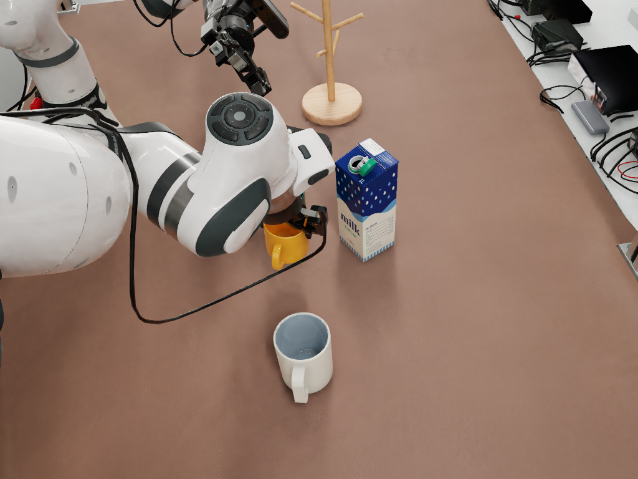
1. Estimate the distance between the camera and the spot at pixel (240, 12). Use inches. Digits only.
42.4
2. Which is at less depth: the grey hub at (591, 120) or the spot at pixel (62, 425)?
spot at pixel (62, 425)
3. the white cup at (306, 375) further than 20 inches from cam
Write 1 for yes and 0 for no.
1
4. camera to the wooden mug stand at (323, 107) distance pls
Use inches. Digits only.
51.9
5. Work out whether the spot at pixel (122, 216) or the spot at pixel (285, 372) is the more distant one.
spot at pixel (285, 372)
6. Can you tell me whether the spot at pixel (55, 131) or the spot at pixel (576, 148) is closer to the camera?
spot at pixel (55, 131)
7. distance camera the spot at pixel (37, 101)
Use inches. Digits only.
46.9
